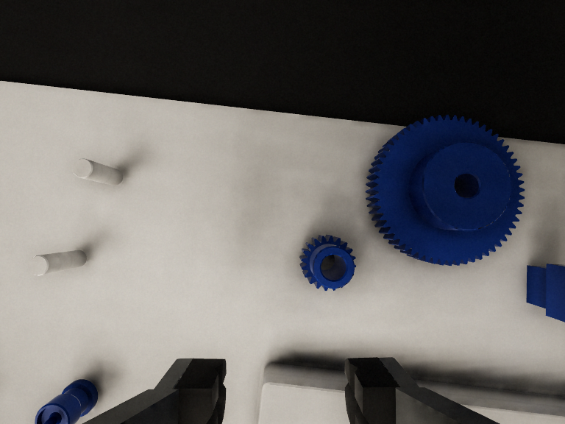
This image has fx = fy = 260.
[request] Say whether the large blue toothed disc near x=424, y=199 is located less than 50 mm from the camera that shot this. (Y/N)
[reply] N.
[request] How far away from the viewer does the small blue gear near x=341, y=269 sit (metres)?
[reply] 0.099 m.
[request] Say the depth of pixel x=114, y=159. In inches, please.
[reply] 4.6 in.
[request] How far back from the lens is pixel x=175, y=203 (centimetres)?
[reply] 11.5 cm.
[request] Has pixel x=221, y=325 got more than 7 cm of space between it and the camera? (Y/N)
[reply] Y.
